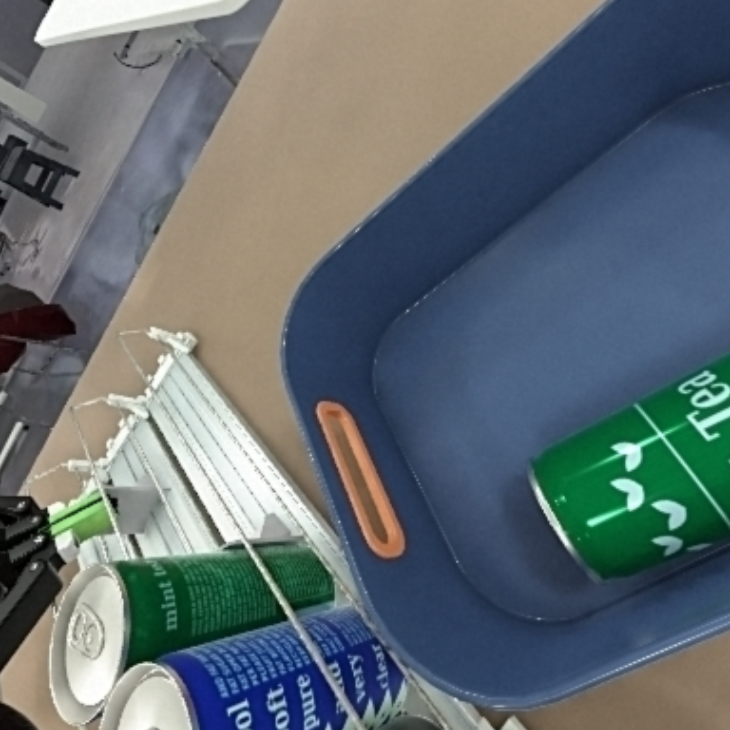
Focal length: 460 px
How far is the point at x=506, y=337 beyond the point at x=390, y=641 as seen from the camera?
8.1 cm
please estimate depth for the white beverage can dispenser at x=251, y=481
33.8 cm
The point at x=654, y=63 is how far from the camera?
21.6 cm
